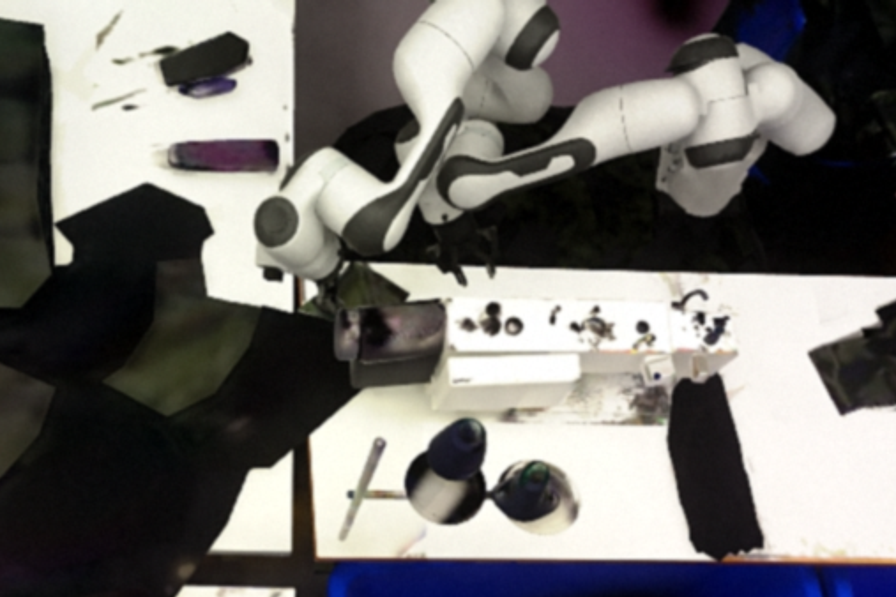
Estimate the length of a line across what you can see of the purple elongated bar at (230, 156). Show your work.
Actual span ≈ 23.0 cm
Edge pixels: (168, 156), (278, 156)
Span in pixels = 278 − 168 = 110 px
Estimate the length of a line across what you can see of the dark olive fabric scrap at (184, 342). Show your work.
Actual span ≈ 26.2 cm
Edge pixels: (154, 409), (207, 295)
Span in pixels = √((207 − 154)² + (409 − 295)²) = 126 px
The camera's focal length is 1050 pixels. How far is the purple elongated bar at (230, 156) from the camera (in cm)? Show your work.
Distance = focal length × actual span ÷ span in pixels = 1050 × 23.0 ÷ 110 = 219.5 cm
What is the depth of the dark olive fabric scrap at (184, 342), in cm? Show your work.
Distance = focal length × actual span ÷ span in pixels = 1050 × 26.2 ÷ 126 = 218.3 cm
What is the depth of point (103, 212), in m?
2.161
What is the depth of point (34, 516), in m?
1.940
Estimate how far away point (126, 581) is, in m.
1.920
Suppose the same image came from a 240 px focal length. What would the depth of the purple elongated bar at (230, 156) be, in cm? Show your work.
Distance = focal length × actual span ÷ span in pixels = 240 × 23.0 ÷ 110 = 50.2 cm
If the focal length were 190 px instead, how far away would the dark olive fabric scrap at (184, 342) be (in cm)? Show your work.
Distance = focal length × actual span ÷ span in pixels = 190 × 26.2 ÷ 126 = 39.5 cm
